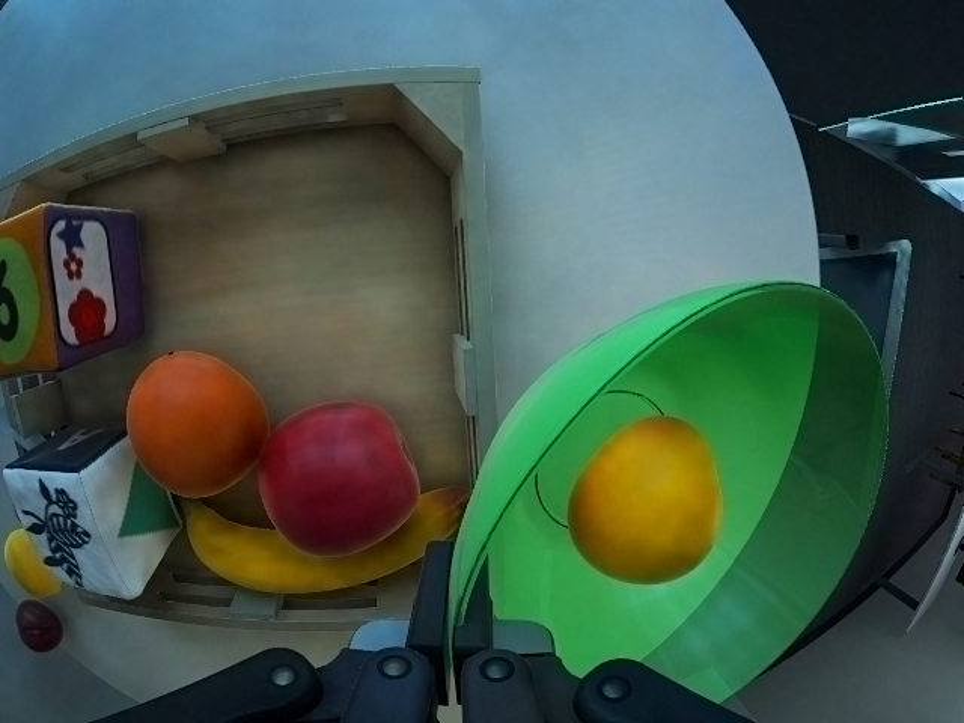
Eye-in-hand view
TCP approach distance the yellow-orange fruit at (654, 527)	0.01 m.
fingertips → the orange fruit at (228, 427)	0.12 m.
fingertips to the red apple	0.08 m.
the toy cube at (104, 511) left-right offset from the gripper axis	Left 0.18 m.
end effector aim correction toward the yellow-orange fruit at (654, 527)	Right 0.06 m, then up 0.00 m.
